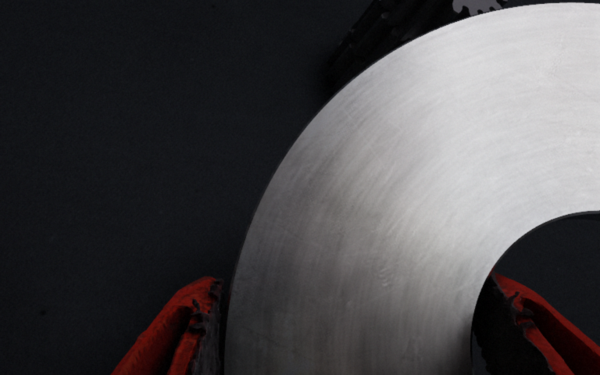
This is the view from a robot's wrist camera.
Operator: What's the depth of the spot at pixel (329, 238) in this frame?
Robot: About 90mm
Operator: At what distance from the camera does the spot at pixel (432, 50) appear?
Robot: About 98mm
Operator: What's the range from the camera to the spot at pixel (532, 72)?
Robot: About 97mm
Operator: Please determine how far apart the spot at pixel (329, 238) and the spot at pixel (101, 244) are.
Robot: About 116mm
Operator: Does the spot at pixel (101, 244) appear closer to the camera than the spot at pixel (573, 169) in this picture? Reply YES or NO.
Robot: NO
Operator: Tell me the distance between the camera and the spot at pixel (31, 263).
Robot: About 166mm
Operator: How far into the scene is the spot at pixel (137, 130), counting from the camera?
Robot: About 197mm
